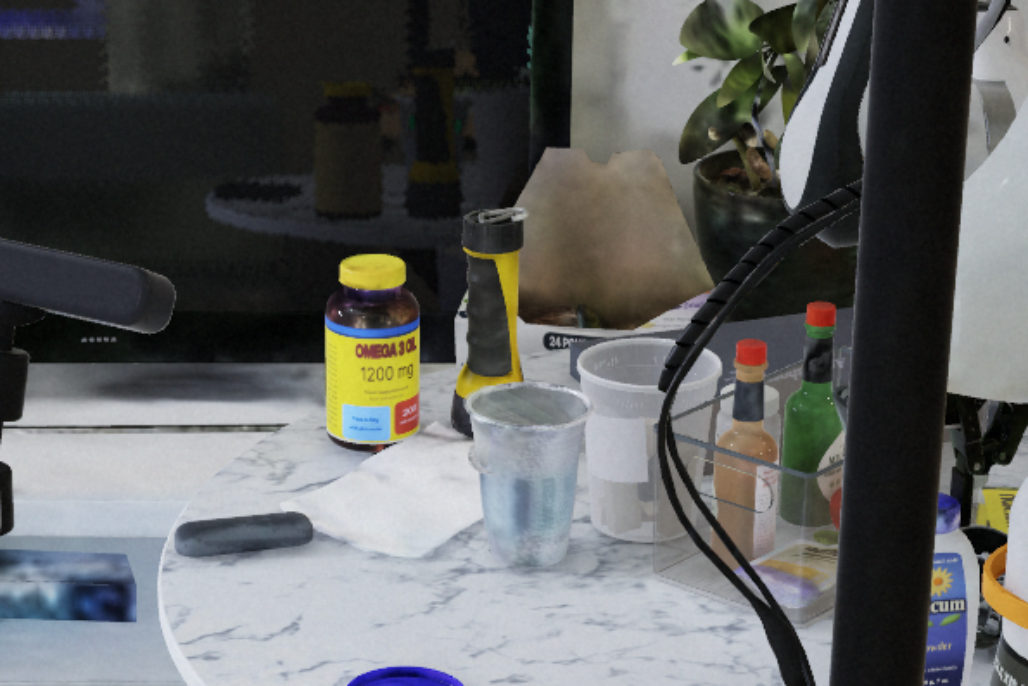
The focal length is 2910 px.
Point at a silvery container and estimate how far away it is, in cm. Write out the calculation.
Location: (548, 443)
Endpoints: (529, 382), (529, 566)
Size in pixels = 566 - 382 = 184 px
Physical size ≈ 14.8 cm
Depth = focal length * physical size / size in pixels = 2910 * 14.8 / 184 = 234.1 cm
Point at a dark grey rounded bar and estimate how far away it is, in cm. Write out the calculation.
Location: (272, 536)
Endpoints: (172, 541), (312, 527)
Size in pixels = sqrt((312 - 172)^2 + (541 - 527)^2) = 141 px
Physical size ≈ 11.2 cm
Depth = focal length * physical size / size in pixels = 2910 * 11.2 / 141 = 231.1 cm
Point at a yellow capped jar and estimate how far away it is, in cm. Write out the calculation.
Location: (387, 386)
Endpoints: (372, 290), (372, 452)
Size in pixels = 452 - 290 = 162 px
Physical size ≈ 14.1 cm
Depth = focal length * physical size / size in pixels = 2910 * 14.1 / 162 = 253.3 cm
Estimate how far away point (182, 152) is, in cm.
294.1
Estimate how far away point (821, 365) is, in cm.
229.8
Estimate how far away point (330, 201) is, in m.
2.960
